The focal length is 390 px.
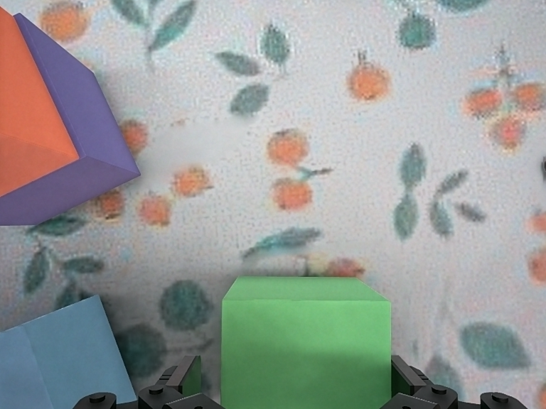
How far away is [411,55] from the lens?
0.238 meters

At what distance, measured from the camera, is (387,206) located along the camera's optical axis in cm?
23.4

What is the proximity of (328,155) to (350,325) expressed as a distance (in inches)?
4.33

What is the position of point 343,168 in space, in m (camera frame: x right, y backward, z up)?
(0.043, -0.235, 0.022)

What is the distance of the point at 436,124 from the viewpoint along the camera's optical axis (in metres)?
0.236

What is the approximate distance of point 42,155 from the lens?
14.6cm

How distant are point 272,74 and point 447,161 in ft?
0.392

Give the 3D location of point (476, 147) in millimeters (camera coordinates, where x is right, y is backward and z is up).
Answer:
(124, -235, 35)

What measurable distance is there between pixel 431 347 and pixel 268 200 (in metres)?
0.132

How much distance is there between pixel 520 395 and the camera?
0.229 metres

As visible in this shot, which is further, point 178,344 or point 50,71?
point 178,344

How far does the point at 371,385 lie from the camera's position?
0.160 meters

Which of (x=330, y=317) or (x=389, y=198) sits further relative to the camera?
(x=389, y=198)

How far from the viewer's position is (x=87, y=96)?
205mm

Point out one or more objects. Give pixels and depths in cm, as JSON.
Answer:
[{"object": "purple cube", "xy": [84, 179], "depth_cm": 19.4}]

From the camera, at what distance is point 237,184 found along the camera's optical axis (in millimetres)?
235

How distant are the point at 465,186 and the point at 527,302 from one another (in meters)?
0.078
